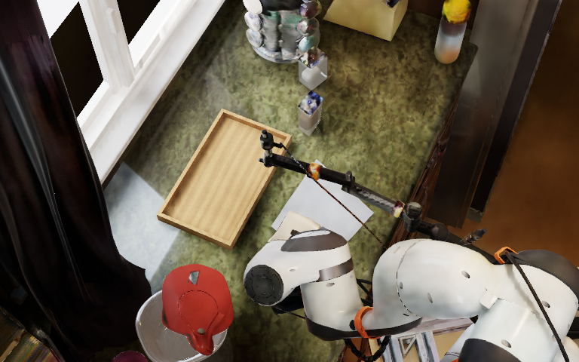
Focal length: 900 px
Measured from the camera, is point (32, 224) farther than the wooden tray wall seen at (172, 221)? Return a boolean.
false

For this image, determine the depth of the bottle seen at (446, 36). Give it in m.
2.10 metres

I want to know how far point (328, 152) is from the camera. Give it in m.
2.06 metres

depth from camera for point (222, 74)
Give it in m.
2.18 metres

